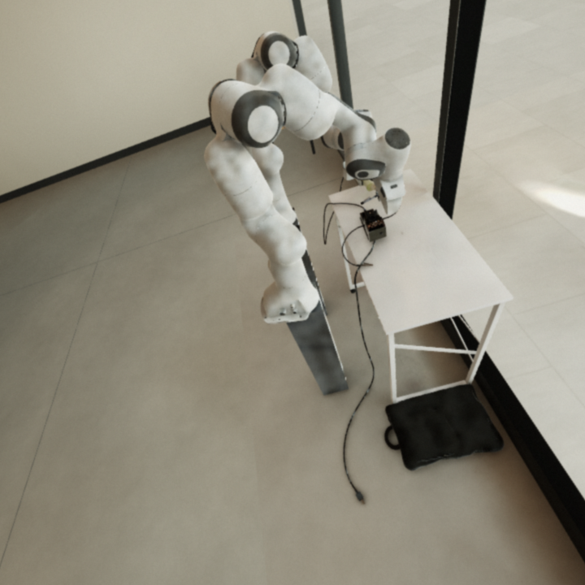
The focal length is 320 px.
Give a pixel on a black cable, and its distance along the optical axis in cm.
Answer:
(357,495), 139.1 cm

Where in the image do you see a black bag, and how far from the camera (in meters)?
(426, 444), 1.371 meters

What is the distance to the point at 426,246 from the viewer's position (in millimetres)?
1187

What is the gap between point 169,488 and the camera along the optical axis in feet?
5.369

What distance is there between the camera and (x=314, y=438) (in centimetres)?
160.0

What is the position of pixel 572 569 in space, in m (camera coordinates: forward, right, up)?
(1.108, 0.980, -0.971)

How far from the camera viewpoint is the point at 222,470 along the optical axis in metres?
1.622

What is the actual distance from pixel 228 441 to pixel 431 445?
1007 mm

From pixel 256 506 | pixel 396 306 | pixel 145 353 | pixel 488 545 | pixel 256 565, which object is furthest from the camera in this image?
pixel 145 353

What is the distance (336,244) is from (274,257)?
5.206 feet

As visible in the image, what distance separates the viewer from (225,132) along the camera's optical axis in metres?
0.704

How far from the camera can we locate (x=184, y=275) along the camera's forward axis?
264.9cm

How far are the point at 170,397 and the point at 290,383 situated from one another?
767mm

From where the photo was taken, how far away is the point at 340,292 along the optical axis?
2112 mm

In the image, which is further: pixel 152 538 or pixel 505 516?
pixel 152 538

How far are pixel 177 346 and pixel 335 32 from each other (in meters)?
2.325

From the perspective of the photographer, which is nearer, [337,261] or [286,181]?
[337,261]

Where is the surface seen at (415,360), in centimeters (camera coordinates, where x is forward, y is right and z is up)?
(170.6, 66.0, -36.3)

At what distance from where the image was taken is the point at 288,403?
5.726ft
